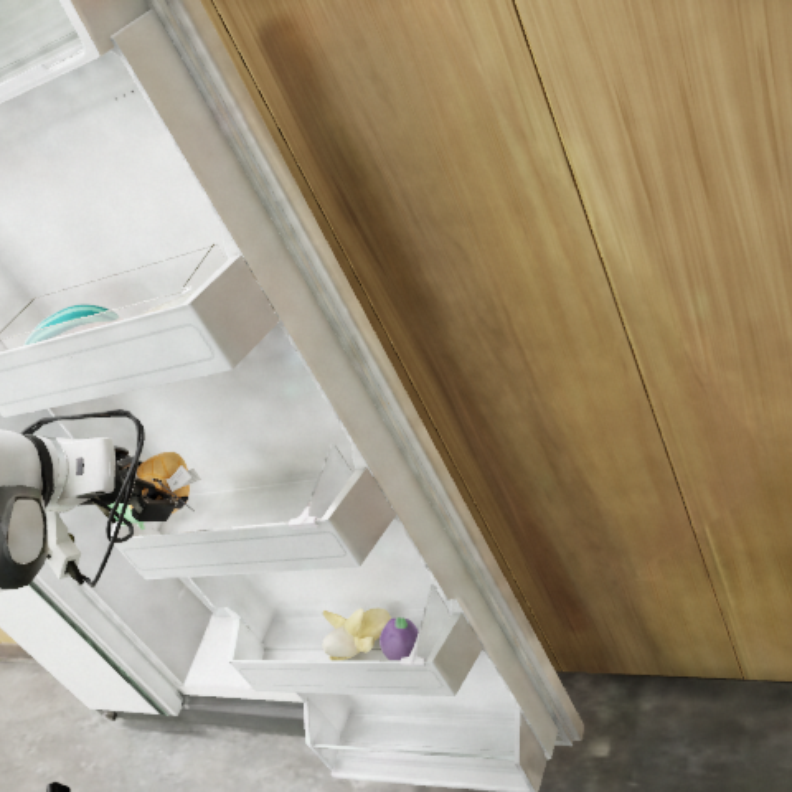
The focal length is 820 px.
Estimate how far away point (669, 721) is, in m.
1.640
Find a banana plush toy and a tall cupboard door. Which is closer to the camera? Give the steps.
Banana plush toy: pixel (344, 641), depth ≈ 136.6 cm
Tall cupboard door: pixel (447, 212), depth ≈ 108.3 cm
Compare the depths: 108.3 < 136.6
Answer: tall cupboard door
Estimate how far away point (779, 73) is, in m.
0.851
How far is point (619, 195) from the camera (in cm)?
99.4
